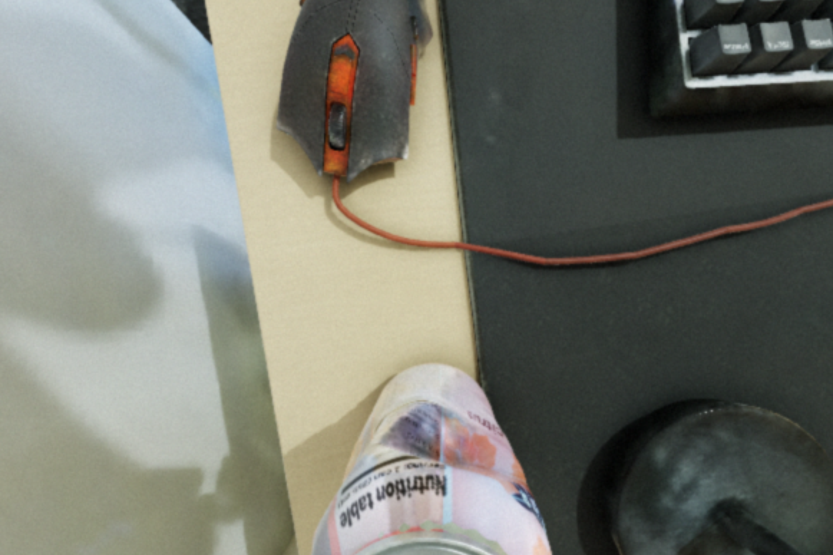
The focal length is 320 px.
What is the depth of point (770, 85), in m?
0.16
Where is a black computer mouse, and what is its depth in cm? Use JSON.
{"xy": [383, 30], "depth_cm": 15.0}
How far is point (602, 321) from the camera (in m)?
0.18
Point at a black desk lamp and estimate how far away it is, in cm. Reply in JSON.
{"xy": [693, 473], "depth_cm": 16.4}
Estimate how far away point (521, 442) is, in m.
0.18
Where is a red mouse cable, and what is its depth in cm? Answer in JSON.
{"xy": [739, 227], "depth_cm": 17.4}
